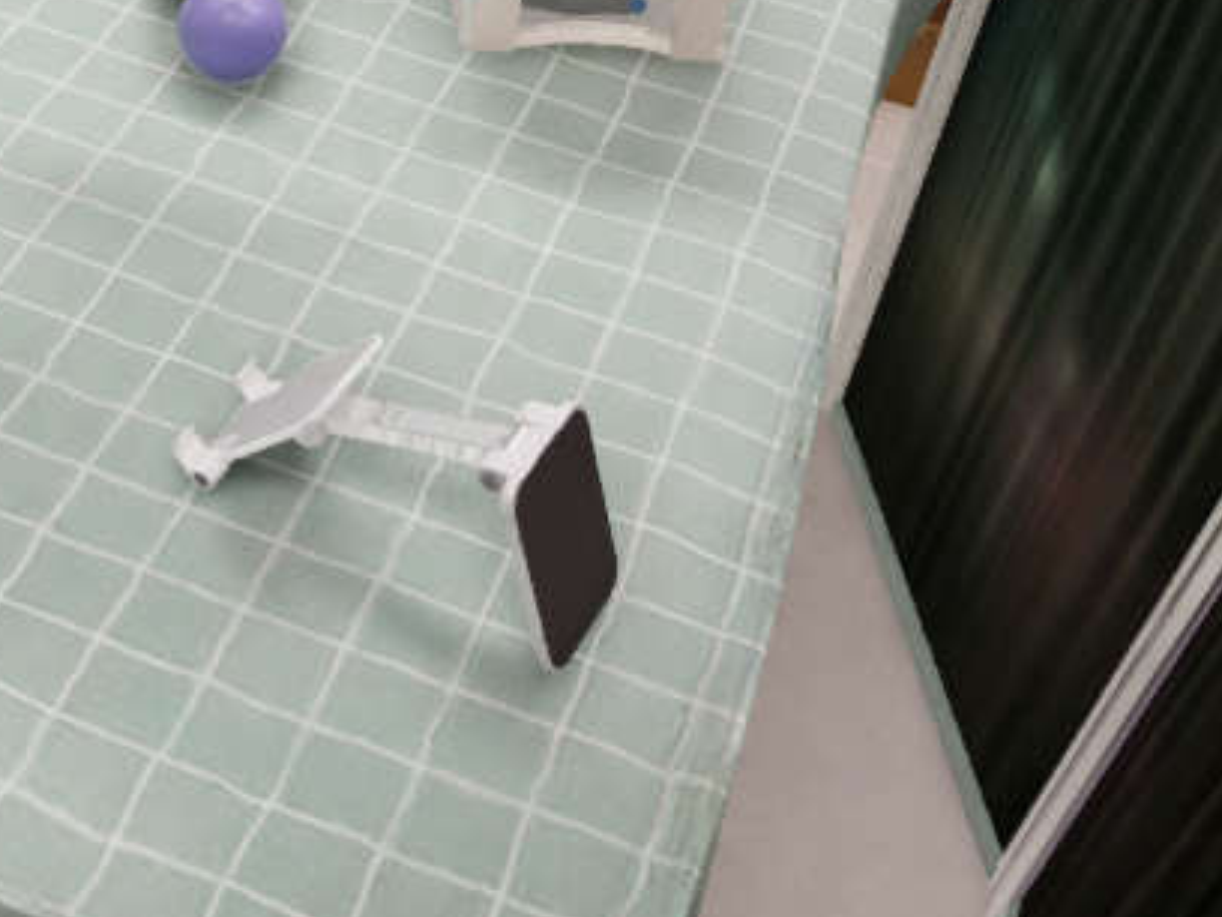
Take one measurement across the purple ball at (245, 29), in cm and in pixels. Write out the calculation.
Physical span ~ 6.1 cm
Edge pixels: (176, 29), (287, 29)
Apparent span = 287 - 176 = 111 px
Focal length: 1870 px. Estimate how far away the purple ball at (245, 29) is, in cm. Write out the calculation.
Depth = focal length * physical span / apparent span = 1870 * 6.1 / 111 = 102.8 cm
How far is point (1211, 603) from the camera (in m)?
1.183
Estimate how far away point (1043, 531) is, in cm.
146.0
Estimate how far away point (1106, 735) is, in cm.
131.3
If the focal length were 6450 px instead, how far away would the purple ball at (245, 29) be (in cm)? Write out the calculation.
Depth = focal length * physical span / apparent span = 6450 * 6.1 / 111 = 354.5 cm
